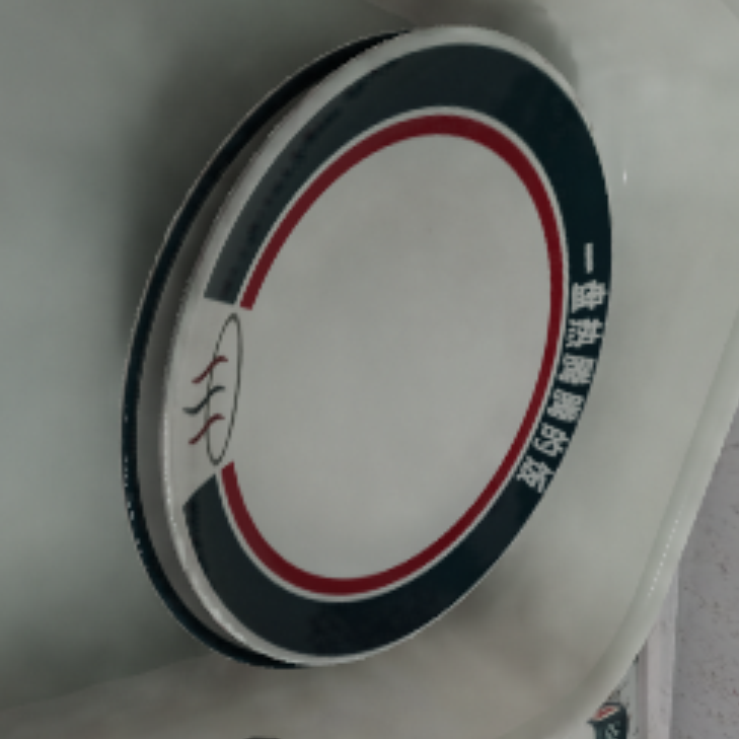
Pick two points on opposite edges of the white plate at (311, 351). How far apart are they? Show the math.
Actual size ≈ 17.1 cm
Opposite edges: (281, 659), (491, 30)
Size in pixels = √((491 − 281)² + (659 − 30)²) = 663 px
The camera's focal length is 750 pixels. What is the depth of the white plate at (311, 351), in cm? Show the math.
Distance from the camera = focal length × actual size / size in pixels = 750 × 17.1 / 663 = 19.3 cm
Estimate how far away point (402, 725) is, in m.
0.254
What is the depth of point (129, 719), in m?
0.215
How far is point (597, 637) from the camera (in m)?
0.311
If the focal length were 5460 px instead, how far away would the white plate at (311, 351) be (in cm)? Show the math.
Distance from the camera = focal length × actual size / size in pixels = 5460 × 17.1 / 663 = 140.8 cm
